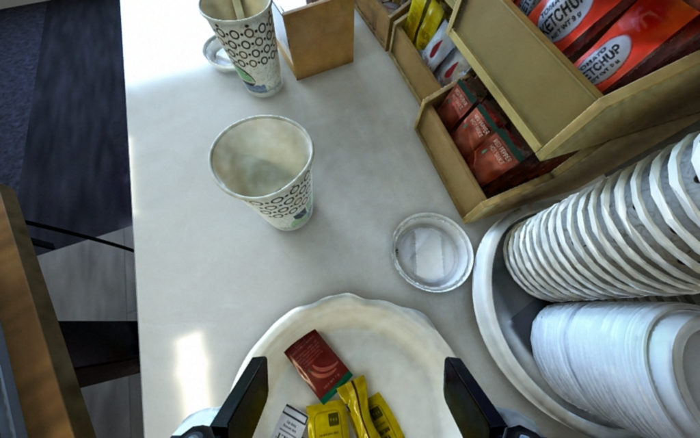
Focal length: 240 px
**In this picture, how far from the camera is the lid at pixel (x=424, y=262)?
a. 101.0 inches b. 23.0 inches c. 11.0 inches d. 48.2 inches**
c

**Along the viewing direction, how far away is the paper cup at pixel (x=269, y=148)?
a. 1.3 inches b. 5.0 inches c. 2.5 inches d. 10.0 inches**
d

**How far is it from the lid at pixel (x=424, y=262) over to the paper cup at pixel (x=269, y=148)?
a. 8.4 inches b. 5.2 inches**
a

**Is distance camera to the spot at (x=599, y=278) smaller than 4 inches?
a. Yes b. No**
b

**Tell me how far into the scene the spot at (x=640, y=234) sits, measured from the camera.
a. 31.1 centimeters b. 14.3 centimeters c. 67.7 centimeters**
b

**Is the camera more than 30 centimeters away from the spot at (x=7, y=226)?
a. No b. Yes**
b

